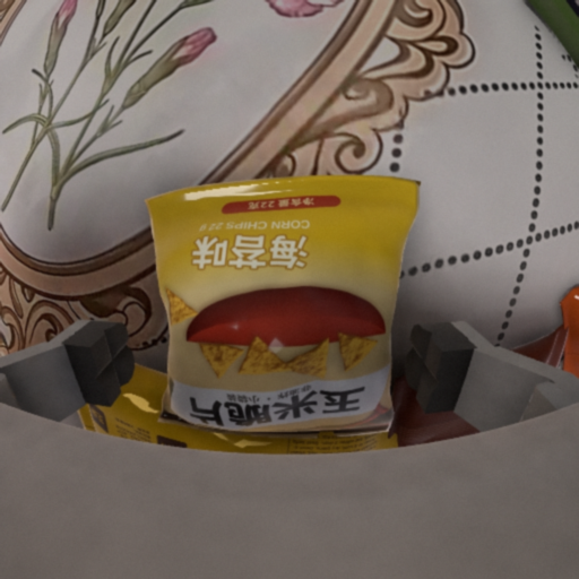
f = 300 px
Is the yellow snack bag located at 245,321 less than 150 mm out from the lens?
yes
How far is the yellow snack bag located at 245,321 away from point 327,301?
roughly 19 mm
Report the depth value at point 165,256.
roughly 75 mm
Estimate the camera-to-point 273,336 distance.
roughly 66 mm
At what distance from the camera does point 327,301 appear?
roughly 68 mm
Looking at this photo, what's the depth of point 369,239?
roughly 76 mm
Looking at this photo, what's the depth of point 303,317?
roughly 67 mm
